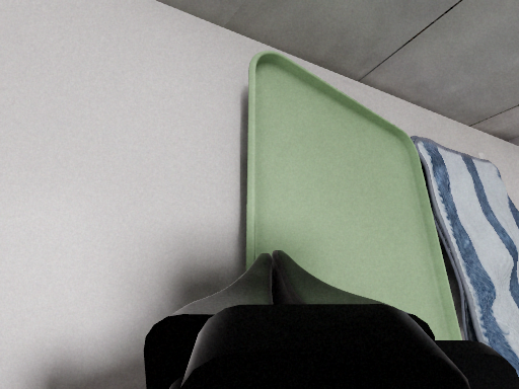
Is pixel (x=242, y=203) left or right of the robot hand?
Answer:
left
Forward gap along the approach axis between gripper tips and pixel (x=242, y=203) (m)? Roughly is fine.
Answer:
~0.08 m
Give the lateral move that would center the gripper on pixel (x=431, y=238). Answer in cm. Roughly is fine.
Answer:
20 cm right
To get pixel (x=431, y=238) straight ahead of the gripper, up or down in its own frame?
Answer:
down
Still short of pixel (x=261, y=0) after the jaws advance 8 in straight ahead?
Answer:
nope
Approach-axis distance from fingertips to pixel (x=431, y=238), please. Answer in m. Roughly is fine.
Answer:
~0.17 m
